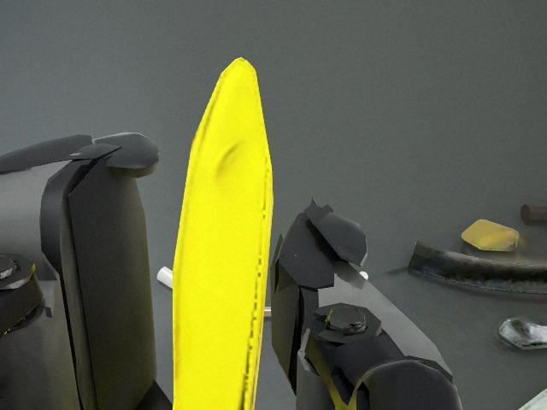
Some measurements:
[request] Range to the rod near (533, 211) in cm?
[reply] about 32.6 centimeters
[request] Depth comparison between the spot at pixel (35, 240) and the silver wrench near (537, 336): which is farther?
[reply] the silver wrench near (537, 336)
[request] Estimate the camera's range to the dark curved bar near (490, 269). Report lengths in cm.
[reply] about 28.3 centimeters
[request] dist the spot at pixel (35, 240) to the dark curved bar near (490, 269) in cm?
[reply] about 24.3 centimeters
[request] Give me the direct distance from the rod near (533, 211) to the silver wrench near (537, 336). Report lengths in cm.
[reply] about 8.4 centimeters
